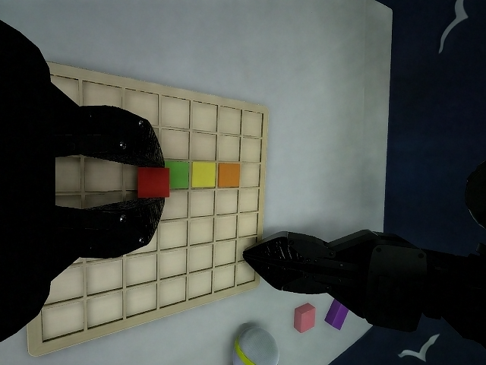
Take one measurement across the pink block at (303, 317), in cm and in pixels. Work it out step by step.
True size ~ 3.3 cm
Edge pixels: (293, 317), (315, 318)
Size in pixels = sqrt((315 - 293)**2 + (318 - 317)**2) = 22 px
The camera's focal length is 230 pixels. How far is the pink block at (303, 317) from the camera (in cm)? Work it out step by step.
Depth = focal length * true size / size in pixels = 230 * 3.3 / 22 = 34.5 cm
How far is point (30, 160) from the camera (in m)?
0.062
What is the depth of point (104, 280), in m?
0.200
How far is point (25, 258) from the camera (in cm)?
6.3
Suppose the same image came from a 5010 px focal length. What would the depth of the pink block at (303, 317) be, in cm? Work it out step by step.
Depth = focal length * true size / size in pixels = 5010 * 3.3 / 22 = 751.5 cm
